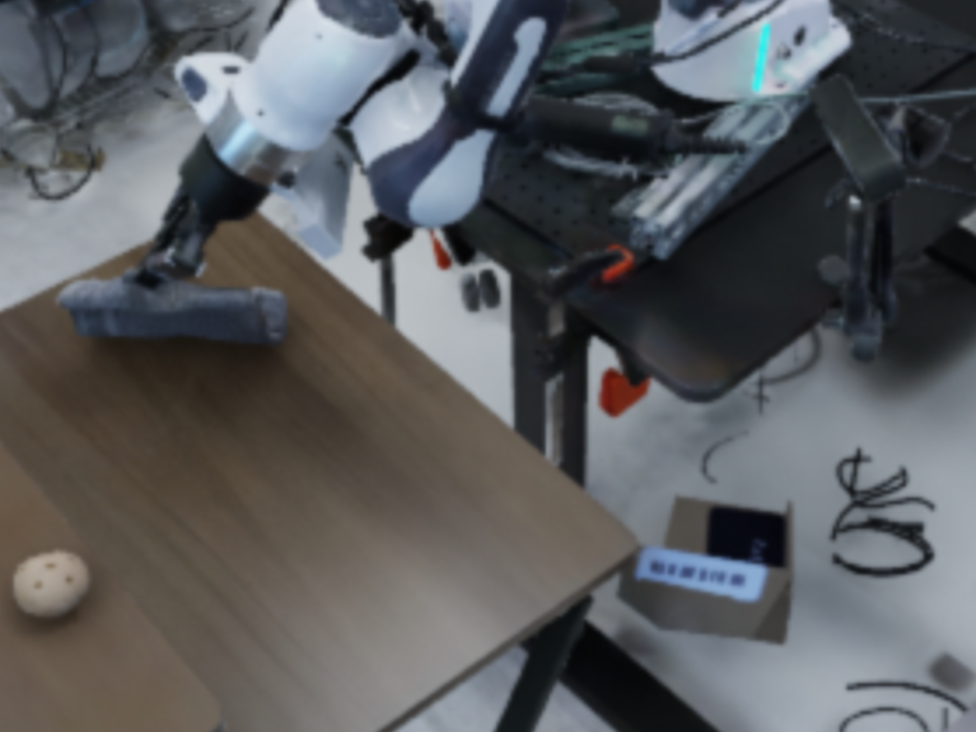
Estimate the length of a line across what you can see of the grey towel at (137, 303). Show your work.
Real size ~ 21.7 cm
Edge pixels: (56, 300), (286, 311)
Apparent size = sqrt((286 - 56)**2 + (311 - 300)**2) = 230 px
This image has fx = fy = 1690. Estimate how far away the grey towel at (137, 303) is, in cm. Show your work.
Depth = focal length * real size / apparent size = 1690 * 21.7 / 230 = 159.4 cm
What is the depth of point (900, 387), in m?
2.61
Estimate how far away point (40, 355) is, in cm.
160.6
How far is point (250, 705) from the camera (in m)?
1.32
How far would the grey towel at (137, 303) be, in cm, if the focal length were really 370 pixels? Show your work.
Depth = focal length * real size / apparent size = 370 * 21.7 / 230 = 34.9 cm
